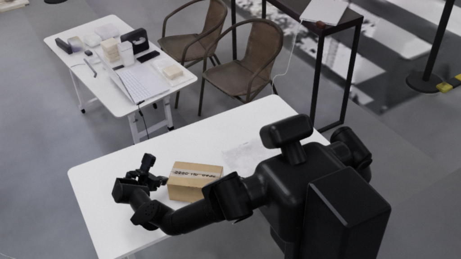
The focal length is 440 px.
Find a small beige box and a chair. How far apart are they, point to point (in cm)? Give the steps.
Small beige box: pixel (167, 71), depth: about 285.5 cm
Chair: pixel (266, 42), depth: about 335.1 cm
Gap in the image plane: about 73.7 cm
Depth gap = 335.1 - 285.5 = 49.6 cm
Straight-line distance = sqrt(gap in the image plane^2 + depth gap^2) = sqrt(73.7^2 + 49.6^2) = 88.8 cm
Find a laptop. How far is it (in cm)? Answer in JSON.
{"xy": [148, 87], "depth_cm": 278.0}
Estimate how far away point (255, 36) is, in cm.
340.7
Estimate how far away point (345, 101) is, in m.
3.368
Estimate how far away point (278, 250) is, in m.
2.673
